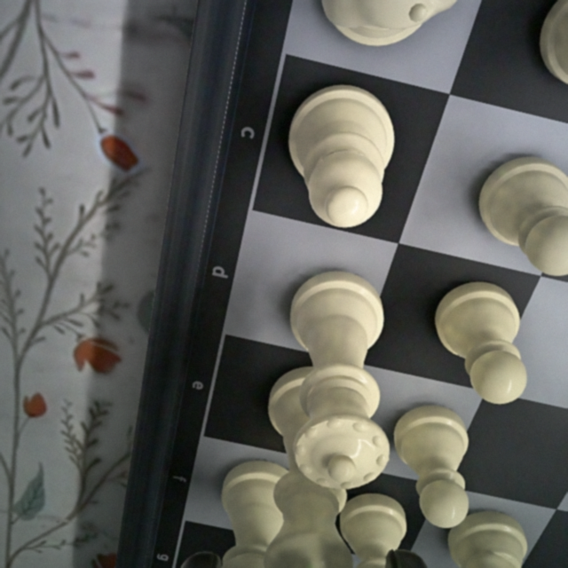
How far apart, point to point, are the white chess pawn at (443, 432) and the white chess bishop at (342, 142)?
The distance is about 68 mm.

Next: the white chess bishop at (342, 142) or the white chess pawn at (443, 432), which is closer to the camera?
It's the white chess bishop.

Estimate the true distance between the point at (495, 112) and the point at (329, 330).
That's roughly 45 mm.

